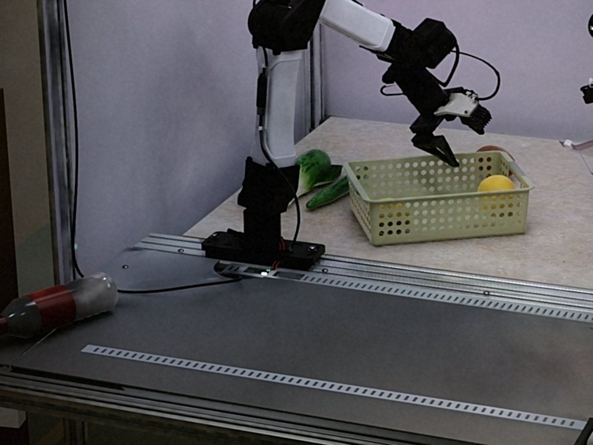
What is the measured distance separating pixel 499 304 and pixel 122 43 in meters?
0.747

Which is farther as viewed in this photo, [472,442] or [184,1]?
[184,1]

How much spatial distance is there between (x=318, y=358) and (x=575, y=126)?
1.159 m

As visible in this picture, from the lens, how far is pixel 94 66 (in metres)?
3.200

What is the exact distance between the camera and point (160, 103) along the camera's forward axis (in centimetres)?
344.9

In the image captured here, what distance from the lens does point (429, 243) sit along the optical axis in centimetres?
339.6

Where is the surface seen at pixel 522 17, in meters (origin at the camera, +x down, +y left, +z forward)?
(-0.395, -0.436, 3.888)

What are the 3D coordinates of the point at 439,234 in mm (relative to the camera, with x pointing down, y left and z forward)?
(21, -241, 3396)

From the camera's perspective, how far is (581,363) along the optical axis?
292.7 cm

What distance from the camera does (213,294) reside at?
10.469 ft

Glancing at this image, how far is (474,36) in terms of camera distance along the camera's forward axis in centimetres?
393.9

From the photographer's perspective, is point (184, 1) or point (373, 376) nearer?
point (373, 376)

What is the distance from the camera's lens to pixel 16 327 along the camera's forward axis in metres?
2.997

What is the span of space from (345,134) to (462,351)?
105.5 centimetres

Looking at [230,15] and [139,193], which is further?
[230,15]

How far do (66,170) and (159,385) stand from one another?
1.415 ft

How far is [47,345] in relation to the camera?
9.893 ft
